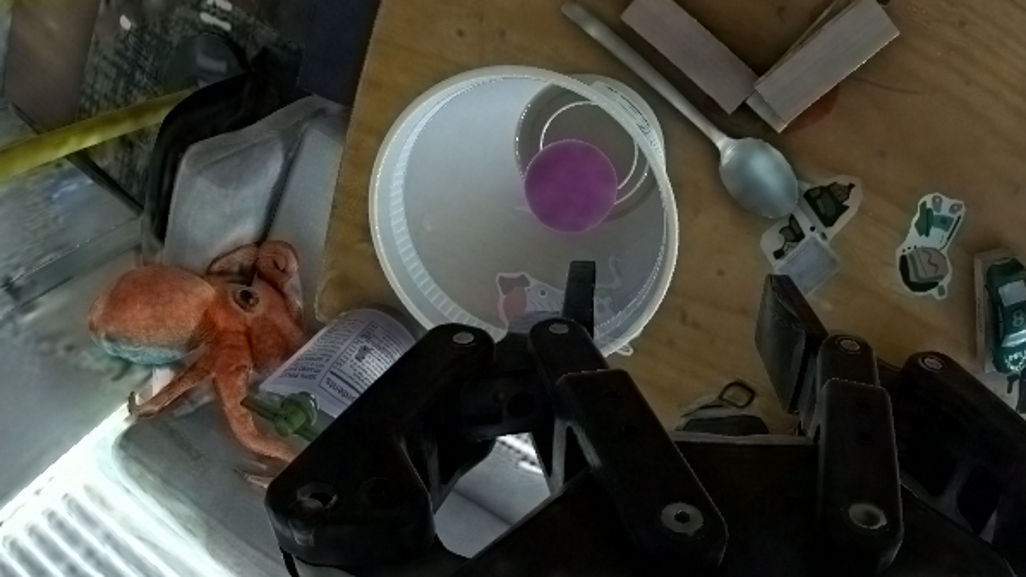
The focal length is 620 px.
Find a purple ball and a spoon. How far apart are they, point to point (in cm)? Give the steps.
Purple ball: pixel (567, 181), depth ≈ 29.9 cm
Spoon: pixel (759, 172), depth ≈ 32.0 cm
Difference in the image plane ≈ 10.4 cm
Depth difference = 32.0 - 29.9 = 2.1 cm
Total distance = √(difference in the image plane² + depth difference²) = √(10.4² + 2.1²) = 10.6 cm
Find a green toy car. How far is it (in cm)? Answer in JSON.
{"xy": [1009, 323], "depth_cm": 28.6}
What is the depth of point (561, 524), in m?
0.079
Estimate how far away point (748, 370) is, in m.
0.377
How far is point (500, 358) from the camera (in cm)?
12.3
